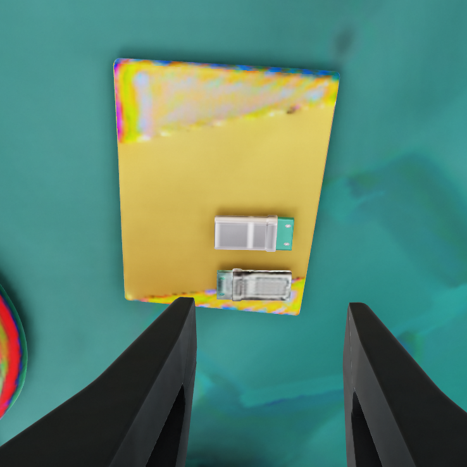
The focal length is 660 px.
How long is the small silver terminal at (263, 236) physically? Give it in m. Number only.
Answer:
0.016
